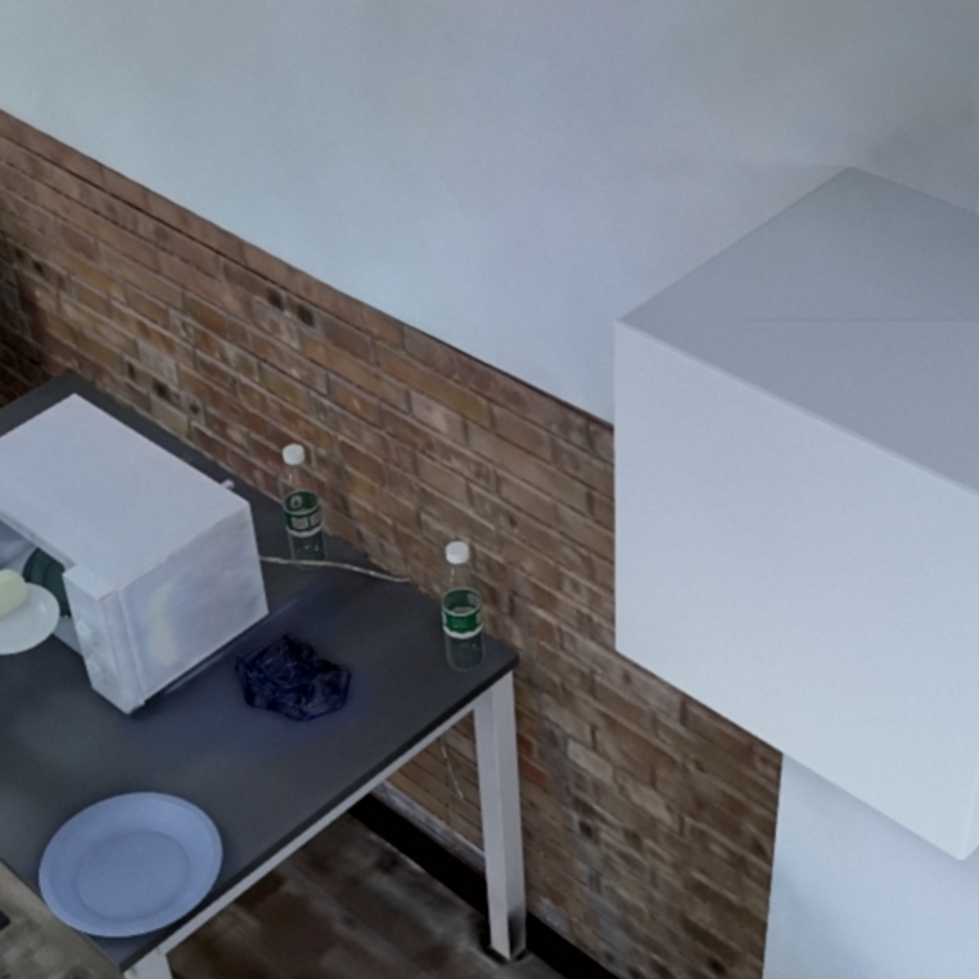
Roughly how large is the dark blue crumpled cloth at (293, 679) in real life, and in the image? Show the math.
Real size ≈ 15.5 cm
Edge pixels: (246, 703), (331, 661)
Apparent size = √((331 − 246)² + (703 − 661)²) = 95 px
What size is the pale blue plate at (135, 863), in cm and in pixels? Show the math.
Real size ≈ 26.7 cm
Edge pixels: (42, 894), (219, 835)
Apparent size = √((219 − 42)² + (894 − 835)²) = 187 px
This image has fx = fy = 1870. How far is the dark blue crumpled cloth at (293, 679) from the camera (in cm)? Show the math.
Depth = focal length × real size ÷ apparent size = 1870 × 15.5 ÷ 95 = 305.1 cm
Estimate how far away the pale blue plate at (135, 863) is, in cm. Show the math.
Depth = focal length × real size ÷ apparent size = 1870 × 26.7 ÷ 187 = 267.0 cm
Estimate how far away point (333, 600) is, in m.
3.140
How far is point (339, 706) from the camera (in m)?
2.952
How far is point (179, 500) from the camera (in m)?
2.950
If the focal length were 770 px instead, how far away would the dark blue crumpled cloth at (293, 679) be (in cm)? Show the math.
Depth = focal length × real size ÷ apparent size = 770 × 15.5 ÷ 95 = 125.6 cm
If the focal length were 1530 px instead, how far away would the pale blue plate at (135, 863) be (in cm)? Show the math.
Depth = focal length × real size ÷ apparent size = 1530 × 26.7 ÷ 187 = 218.5 cm
